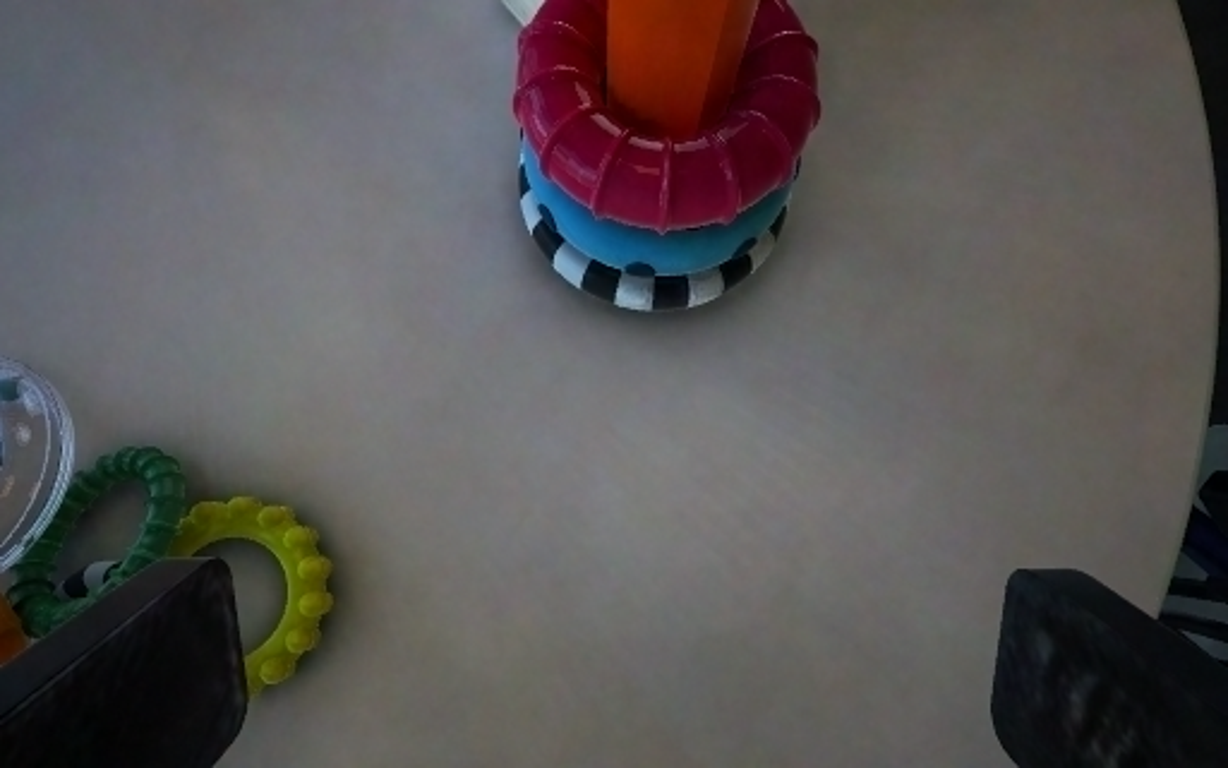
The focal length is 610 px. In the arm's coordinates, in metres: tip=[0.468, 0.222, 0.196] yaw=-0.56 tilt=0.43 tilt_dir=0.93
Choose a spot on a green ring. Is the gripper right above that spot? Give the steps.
Green ring: pixel (157, 531)
Spot straight below the gripper: (601, 544)
Gap right in the picture ≈ -0.138 m
Gap up in the picture ≈ 0.006 m
Picture right, in the arm's axes = (cos(yaw), sin(yaw)) = (cos(-0.56), sin(-0.56)) = (0.847, -0.531)
Picture up, in the arm's axes = (-sin(yaw), cos(yaw)) = (0.531, 0.847)
Move = gap right × picture right + gap up × picture up = -0.138 × (0.847, -0.531) + 0.006 × (0.531, 0.847) = (-0.114, 0.078) m
New position = tip + move = (0.468, 0.222) + (-0.114, 0.078) = (0.354, 0.300) m
Length of the move = √((-0.114)² + 0.078²) = 0.138 m
Lined up (within 0.02 m)? 0.138 ≥ 0.02, so no
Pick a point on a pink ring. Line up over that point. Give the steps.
Pink ring: pixel (619, 176)
Spot straight below the gripper: (601, 544)
Gap right in the picture ≈ 0.004 m
Gap up in the picture ≈ 0.103 m
Picture right, in the arm's axes = (cos(yaw), sin(yaw)) = (cos(-0.56), sin(-0.56)) = (0.847, -0.531)
Picture up, in the arm's axes = (-sin(yaw), cos(yaw)) = (0.531, 0.847)
Move = gap right × picture right + gap up × picture up = 0.004 × (0.847, -0.531) + 0.103 × (0.531, 0.847) = (0.058, 0.085) m
New position = tip + move = (0.468, 0.222) + (0.058, 0.085) = (0.526, 0.307) m
Length of the move = √(0.058² + 0.085²) = 0.103 m
Already lined up (within 0.02 m)? 0.103 ≥ 0.02, so no
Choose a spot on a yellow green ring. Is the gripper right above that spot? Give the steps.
Yellow green ring: pixel (296, 550)
Spot straight below the gripper: (601, 544)
Gap right in the picture ≈ -0.104 m
Gap up in the picture ≈ -0.002 m
Picture right, in the arm's axes = (cos(yaw), sin(yaw)) = (cos(-0.56), sin(-0.56)) = (0.847, -0.531)
Picture up, in the arm's axes = (-sin(yaw), cos(yaw)) = (0.531, 0.847)
Move = gap right × picture right + gap up × picture up = -0.104 × (0.847, -0.531) + (-0.002) × (0.531, 0.847) = (-0.089, 0.054) m
New position = tip + move = (0.468, 0.222) + (-0.089, 0.054) = (0.379, 0.276) m
Length of the move = √((-0.089)² + 0.054²) = 0.104 m
Lined up (within 0.02 m)? 0.104 ≥ 0.02, so no
